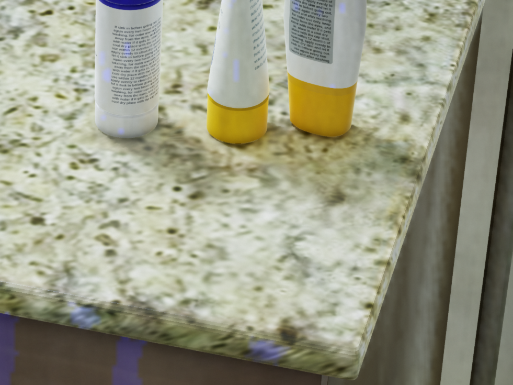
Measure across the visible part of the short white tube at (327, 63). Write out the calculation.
True size: about 4.0 cm
Edges: (286, 63), (360, 63)
Apparent size = 360 - 286 = 74 px
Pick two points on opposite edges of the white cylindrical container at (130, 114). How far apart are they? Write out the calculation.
True size: about 3.5 cm
Edges: (95, 64), (160, 65)
Apparent size = sqrt((160 - 95)^2 + (65 - 64)^2) = 65 px
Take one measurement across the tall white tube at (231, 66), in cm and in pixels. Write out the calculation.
True size: about 3.0 cm
Edges: (210, 66), (267, 67)
Apparent size = sqrt((267 - 210)^2 + (67 - 66)^2) = 57 px
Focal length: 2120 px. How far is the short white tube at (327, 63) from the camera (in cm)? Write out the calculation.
Distance = focal length * true size / apparent size = 2120 * 4.0 / 74 = 114.6 cm
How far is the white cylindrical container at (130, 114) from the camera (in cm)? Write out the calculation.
Distance = focal length * true size / apparent size = 2120 * 3.5 / 65 = 114.2 cm
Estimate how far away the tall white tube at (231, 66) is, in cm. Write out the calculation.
Distance = focal length * true size / apparent size = 2120 * 3.0 / 57 = 111.6 cm
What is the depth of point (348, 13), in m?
1.098
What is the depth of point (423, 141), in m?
1.146
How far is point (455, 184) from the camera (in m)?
1.554
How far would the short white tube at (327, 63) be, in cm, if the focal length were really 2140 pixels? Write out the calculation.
Distance = focal length * true size / apparent size = 2140 * 4.0 / 74 = 115.7 cm
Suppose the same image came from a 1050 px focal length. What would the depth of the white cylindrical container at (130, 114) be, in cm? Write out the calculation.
Distance = focal length * true size / apparent size = 1050 * 3.5 / 65 = 56.5 cm
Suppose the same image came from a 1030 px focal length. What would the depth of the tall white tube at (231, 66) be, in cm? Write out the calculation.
Distance = focal length * true size / apparent size = 1030 * 3.0 / 57 = 54.2 cm
